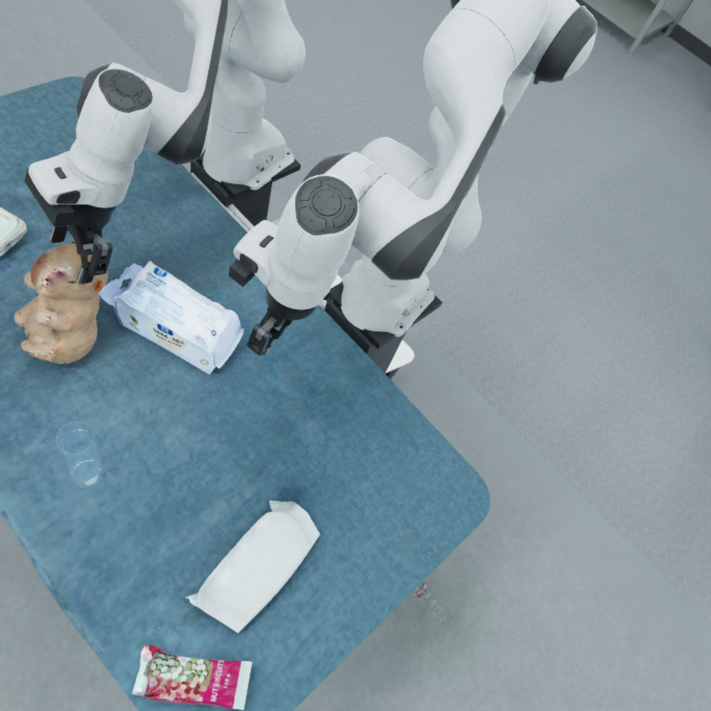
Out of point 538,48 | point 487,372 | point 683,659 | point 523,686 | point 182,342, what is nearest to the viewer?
point 538,48

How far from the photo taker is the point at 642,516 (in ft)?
7.14

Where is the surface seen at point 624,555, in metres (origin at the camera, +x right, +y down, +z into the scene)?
(0.859, 0.637, 2.085)

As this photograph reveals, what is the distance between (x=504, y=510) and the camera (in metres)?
2.07

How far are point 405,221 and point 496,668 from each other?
150.2cm

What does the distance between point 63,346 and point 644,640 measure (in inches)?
71.51

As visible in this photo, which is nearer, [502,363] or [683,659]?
[683,659]

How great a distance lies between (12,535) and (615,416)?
1.98 metres

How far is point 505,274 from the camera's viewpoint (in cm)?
263.4

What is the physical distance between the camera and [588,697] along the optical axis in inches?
71.86

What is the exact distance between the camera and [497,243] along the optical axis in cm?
271.8

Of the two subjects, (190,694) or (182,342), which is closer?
(190,694)

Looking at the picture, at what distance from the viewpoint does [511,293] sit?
258.4 centimetres

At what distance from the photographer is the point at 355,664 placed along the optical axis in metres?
1.74

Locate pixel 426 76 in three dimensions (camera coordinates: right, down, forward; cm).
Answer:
(9.1, -35.7, 83.5)

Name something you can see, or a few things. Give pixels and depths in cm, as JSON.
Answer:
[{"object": "pink snack bag", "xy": [224, 678], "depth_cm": 95.3}, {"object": "wipes packet", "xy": [148, 296], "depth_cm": 120.7}, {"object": "brown capybara plush", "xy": [50, 317], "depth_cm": 108.6}, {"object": "white pouch", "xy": [271, 568], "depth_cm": 105.0}]

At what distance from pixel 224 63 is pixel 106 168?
0.53 meters

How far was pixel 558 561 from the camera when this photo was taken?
2023mm
